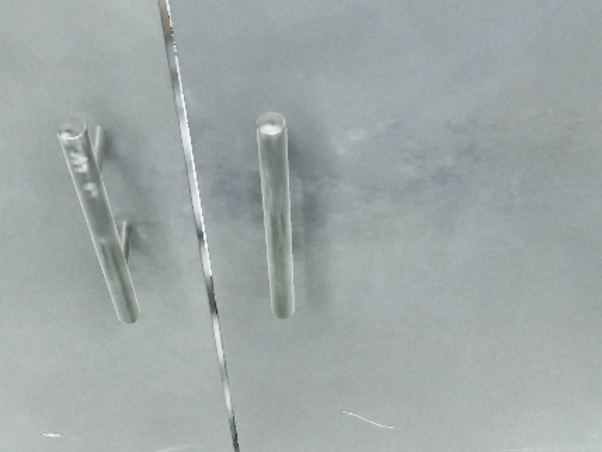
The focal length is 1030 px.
How far is the point at (322,284) from me, looking through this camera? Roughly is fine.
=> approx. 23 inches
By what amount is the point at (577,379) deeper than the point at (233,228)? Roughly is fine.
=> approx. 7 inches
I'd like the distance from the camera to the point at (111,445). Roughly is fine.
=> approx. 30 inches
